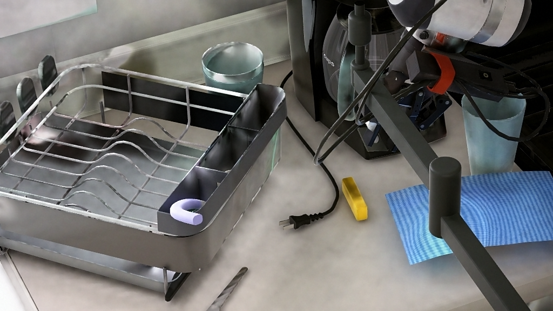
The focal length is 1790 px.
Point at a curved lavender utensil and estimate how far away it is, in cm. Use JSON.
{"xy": [180, 206], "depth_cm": 225.2}
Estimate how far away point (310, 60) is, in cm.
260.8
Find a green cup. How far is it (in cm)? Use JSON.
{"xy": [228, 59], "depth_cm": 260.6}
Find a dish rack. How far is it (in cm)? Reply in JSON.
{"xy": [185, 103], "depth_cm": 257.3}
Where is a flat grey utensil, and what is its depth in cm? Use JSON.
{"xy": [224, 294], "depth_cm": 236.2}
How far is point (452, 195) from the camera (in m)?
2.01
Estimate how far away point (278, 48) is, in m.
2.80
